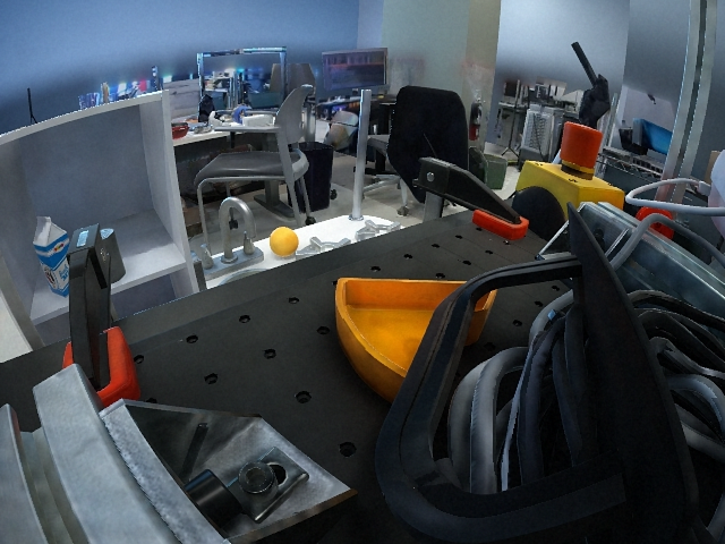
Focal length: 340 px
- For this photo, is pixel (509, 409) or the coiled cable @ (513, 459) closer to the camera?
- The coiled cable @ (513, 459), I think.
- Calculate the distance from the clamp @ (501, 221) to the coiled cable @ (513, 459).
- Best guess: 194 mm.
- Estimate, in the real 3D scene, the distance from pixel (367, 435) to pixel (121, 385).
- roughly 86 mm
- Next: pixel (121, 385) or the clamp @ (501, 221), which is closer to the camera?
- Should be pixel (121, 385).
- Looking at this photo, what's the depth of pixel (367, 435)?
- I'd estimate 101 mm.
- So how far away from us is pixel (591, 398) in this picture?
- That's 65 mm.
